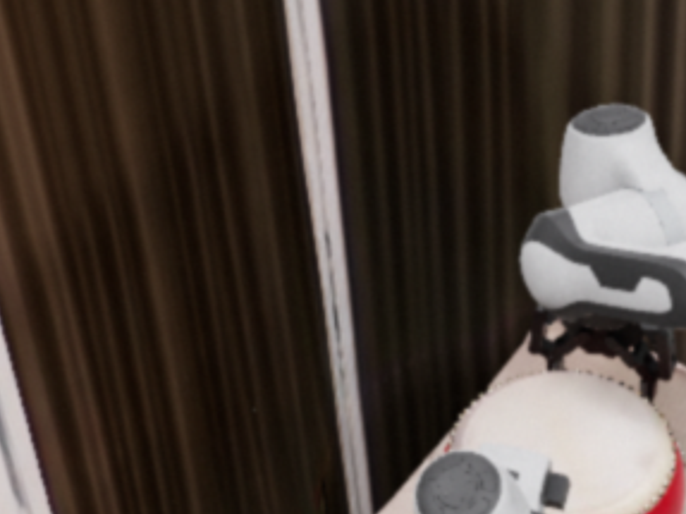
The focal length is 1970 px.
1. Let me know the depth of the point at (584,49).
about 2.10 m
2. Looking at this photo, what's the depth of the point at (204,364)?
about 2.09 m
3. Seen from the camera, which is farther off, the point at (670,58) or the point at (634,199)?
the point at (670,58)
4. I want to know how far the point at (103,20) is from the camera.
about 1.76 m
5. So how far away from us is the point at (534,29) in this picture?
about 2.07 m
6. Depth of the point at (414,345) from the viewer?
about 2.33 m
